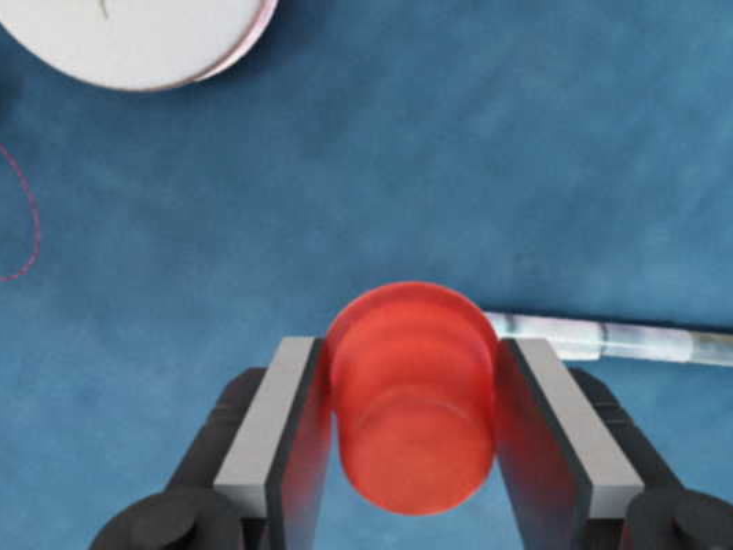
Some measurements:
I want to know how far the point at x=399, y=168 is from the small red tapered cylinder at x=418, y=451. Approximately 9.5 cm
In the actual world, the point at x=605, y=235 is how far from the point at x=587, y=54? Approximately 5.1 cm
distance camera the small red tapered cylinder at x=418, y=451 Approximately 7.2 cm
